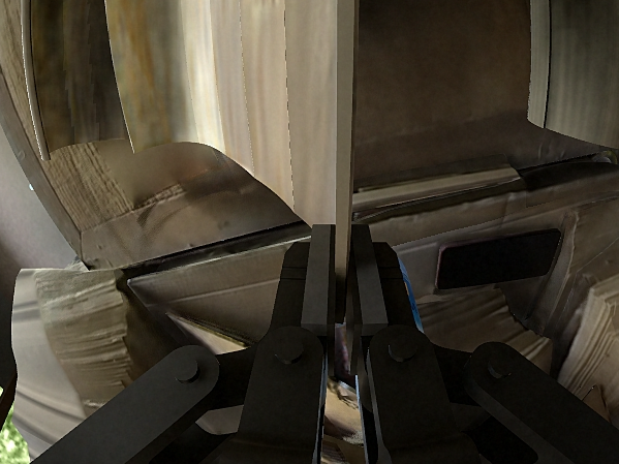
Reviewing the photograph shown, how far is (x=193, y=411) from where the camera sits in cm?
4.2

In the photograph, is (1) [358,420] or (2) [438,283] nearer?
(1) [358,420]

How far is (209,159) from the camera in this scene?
0.335 meters

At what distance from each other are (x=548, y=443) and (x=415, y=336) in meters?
0.033

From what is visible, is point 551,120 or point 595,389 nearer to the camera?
point 551,120

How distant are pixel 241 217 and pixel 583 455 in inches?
15.03

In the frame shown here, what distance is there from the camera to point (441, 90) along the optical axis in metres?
0.272

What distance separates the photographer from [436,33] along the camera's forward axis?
23.7 cm

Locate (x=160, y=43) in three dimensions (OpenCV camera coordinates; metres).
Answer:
(-0.101, -0.124, 0.158)

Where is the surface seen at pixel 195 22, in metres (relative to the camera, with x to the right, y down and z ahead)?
(-0.069, -0.122, 0.140)

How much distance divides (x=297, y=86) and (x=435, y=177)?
0.258m

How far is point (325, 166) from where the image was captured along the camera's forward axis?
88 mm

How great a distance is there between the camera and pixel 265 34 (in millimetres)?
94

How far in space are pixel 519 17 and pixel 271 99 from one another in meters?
0.311

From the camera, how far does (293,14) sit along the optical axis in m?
0.074

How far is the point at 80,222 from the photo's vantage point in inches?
15.80

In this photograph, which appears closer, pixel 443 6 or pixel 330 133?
pixel 330 133
